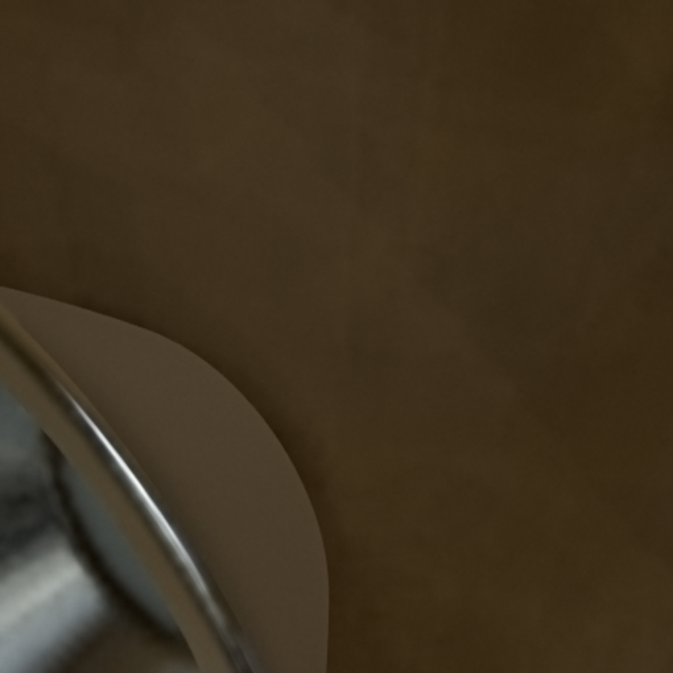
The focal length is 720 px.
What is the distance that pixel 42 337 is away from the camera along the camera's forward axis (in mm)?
88

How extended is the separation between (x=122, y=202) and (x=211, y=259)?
2.3 centimetres

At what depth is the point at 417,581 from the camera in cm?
19.5

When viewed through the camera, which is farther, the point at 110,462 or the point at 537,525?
the point at 537,525

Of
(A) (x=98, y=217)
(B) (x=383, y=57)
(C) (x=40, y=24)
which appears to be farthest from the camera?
(A) (x=98, y=217)

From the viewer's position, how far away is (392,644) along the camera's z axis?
0.706 feet

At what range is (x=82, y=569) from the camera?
0.561 ft

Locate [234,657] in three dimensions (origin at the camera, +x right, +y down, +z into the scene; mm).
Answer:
(-9, 29, 67)

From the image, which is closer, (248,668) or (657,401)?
(248,668)

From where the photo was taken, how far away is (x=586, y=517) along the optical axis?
16.2 centimetres

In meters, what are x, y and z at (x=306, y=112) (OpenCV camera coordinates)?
(-0.005, -0.042, 0.132)

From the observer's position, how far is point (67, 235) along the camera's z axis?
0.560ft

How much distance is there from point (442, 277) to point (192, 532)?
7.9 cm

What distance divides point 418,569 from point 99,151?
0.427 feet

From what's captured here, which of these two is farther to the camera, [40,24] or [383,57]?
[40,24]

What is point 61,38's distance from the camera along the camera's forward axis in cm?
14.3

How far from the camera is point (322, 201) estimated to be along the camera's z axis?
0.141 metres

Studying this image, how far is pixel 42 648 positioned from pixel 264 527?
0.326 feet

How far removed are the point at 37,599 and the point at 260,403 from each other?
6.6cm

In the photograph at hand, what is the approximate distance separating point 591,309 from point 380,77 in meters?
0.058

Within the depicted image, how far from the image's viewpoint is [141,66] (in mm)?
140

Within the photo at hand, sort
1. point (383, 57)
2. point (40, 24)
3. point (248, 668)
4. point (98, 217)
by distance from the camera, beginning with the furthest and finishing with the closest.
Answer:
point (98, 217)
point (40, 24)
point (383, 57)
point (248, 668)

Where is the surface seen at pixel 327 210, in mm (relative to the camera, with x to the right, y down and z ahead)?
(-2, -25, 142)
